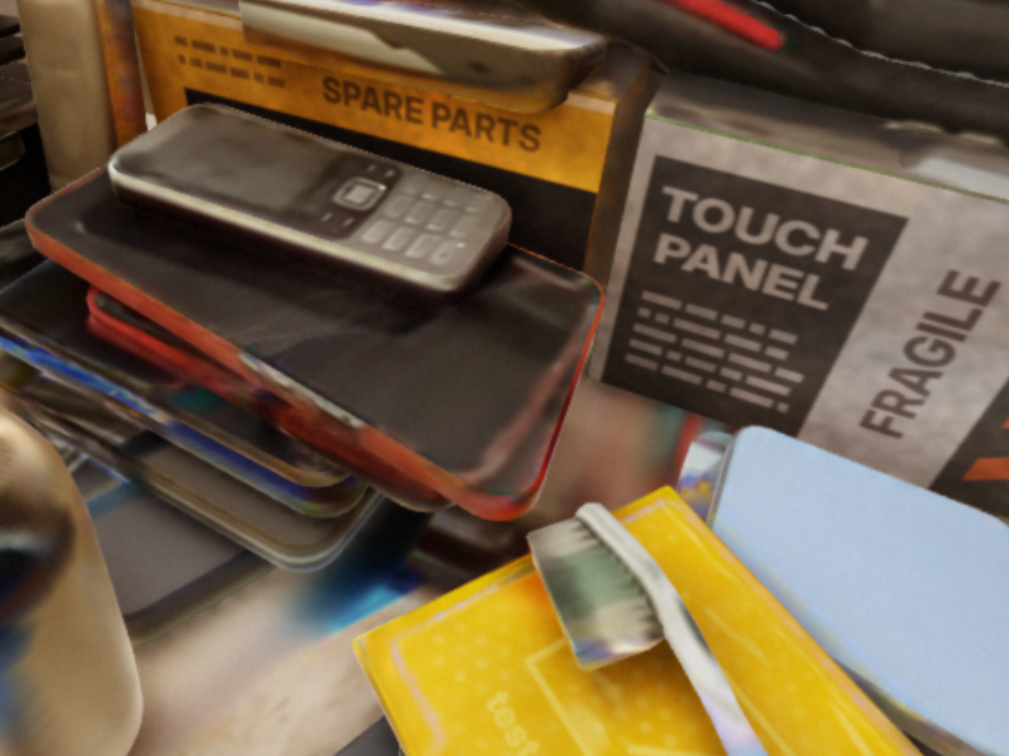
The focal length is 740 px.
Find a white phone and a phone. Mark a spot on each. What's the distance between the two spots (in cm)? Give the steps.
White phone: pixel (498, 53), depth ≈ 18.8 cm
Phone: pixel (346, 343), depth ≈ 18.1 cm
Gap in the image plane ≈ 8.2 cm
Depth gap = 18.8 − 18.1 = 0.7 cm
Total distance = √(gap in the image plane² + depth gap²) = √(8.2² + 0.7²) = 8.2 cm
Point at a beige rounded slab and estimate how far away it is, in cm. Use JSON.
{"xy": [82, 2], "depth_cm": 23.0}
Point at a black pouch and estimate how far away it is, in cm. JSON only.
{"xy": [836, 75], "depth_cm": 20.4}
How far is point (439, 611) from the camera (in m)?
0.163
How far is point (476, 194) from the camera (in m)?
0.213
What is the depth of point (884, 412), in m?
0.220
